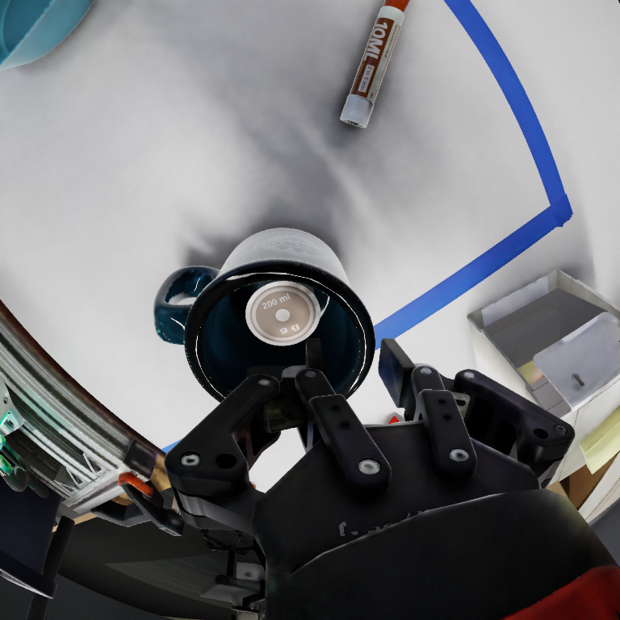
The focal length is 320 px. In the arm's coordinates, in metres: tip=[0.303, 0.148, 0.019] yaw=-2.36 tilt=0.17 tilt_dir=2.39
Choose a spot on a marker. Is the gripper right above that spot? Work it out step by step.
Marker: pixel (379, 43)
Where the gripper would land: (335, 296)
Error right in the picture ≈ 0.020 m
Error up in the picture ≈ 0.185 m
Picture right, in the arm's axes = (cos(yaw), sin(yaw)) = (cos(-2.36), sin(-2.36)) = (-0.710, -0.704)
Picture up, in the arm's axes = (-sin(yaw), cos(yaw)) = (0.704, -0.710)
Move = error right × picture right + error up × picture up = 0.020 × (-0.710, -0.704) + 0.185 × (0.704, -0.710) = (0.116, -0.145) m
New position = tip + move = (0.303, 0.148) + (0.116, -0.145) = (0.419, 0.003) m
Distance to move = √(0.116² + (-0.145)²) = 0.186 m
Lined up (within 0.02 m)? 0.186 ≥ 0.02, so no
